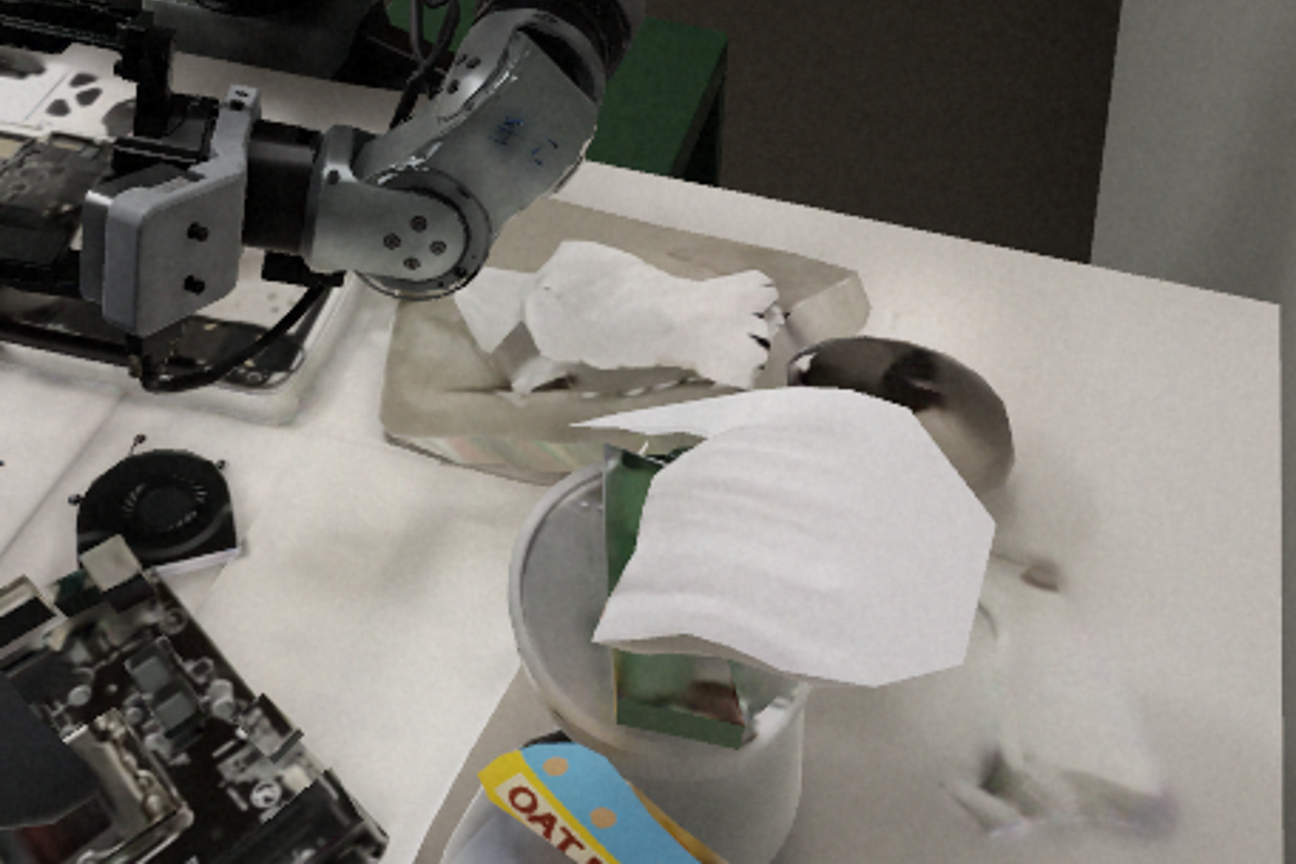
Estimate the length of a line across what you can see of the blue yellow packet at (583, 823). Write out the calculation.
True span ≈ 2.7 cm
Edge pixels: (564, 852), (619, 774)
Span in pixels = √((619 − 564)² + (852 − 774)²) = 95 px
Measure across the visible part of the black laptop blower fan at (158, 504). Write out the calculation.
True span ≈ 6.6 cm
Edge pixels: (77, 515), (232, 496)
Span in pixels = √((232 − 77)² + (515 − 496)²) = 156 px
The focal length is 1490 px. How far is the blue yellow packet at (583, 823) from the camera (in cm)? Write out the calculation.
Depth = focal length × true span ÷ span in pixels = 1490 × 2.7 ÷ 95 = 42.3 cm
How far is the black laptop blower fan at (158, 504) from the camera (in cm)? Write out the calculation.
Depth = focal length × true span ÷ span in pixels = 1490 × 6.6 ÷ 156 = 63.0 cm
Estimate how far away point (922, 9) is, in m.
2.247
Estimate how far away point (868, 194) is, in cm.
195.2
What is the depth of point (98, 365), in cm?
70.4
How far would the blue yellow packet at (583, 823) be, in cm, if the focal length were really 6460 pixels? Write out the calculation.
Depth = focal length × true span ÷ span in pixels = 6460 × 2.7 ÷ 95 = 183.6 cm
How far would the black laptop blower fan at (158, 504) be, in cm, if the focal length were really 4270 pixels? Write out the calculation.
Depth = focal length × true span ÷ span in pixels = 4270 × 6.6 ÷ 156 = 180.7 cm
